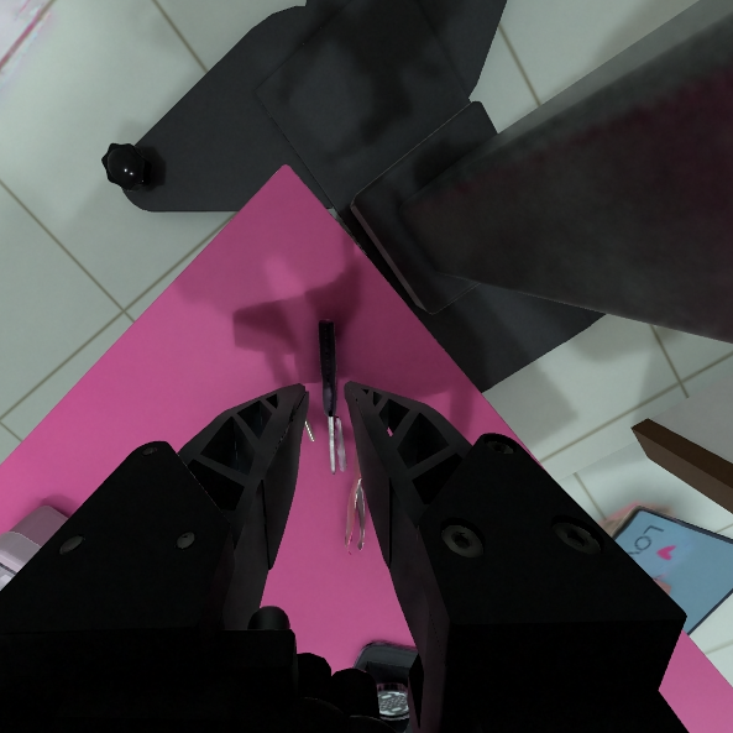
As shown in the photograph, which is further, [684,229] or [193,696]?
[684,229]

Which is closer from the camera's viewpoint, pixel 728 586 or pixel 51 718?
pixel 51 718

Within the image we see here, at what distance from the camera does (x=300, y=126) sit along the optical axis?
0.40m

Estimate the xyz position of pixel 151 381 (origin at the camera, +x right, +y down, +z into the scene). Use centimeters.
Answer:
(-10.7, 0.5, 13.3)

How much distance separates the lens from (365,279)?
0.422 feet

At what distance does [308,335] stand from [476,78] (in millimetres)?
548

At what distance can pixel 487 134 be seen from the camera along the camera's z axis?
38.7cm

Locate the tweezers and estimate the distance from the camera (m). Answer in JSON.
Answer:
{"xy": [355, 491], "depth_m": 0.165}

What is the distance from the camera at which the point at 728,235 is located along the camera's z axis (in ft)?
0.36

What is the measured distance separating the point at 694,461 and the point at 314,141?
893 mm

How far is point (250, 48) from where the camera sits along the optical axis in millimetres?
355

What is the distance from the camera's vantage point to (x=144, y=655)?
3.3 cm

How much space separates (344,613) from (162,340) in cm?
19.8

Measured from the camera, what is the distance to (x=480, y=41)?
40.3 cm

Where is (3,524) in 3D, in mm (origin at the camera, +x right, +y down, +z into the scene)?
(-209, 87, 153)

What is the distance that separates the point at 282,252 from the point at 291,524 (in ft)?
0.49

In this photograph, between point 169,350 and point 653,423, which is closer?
point 169,350

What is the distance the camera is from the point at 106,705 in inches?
1.26
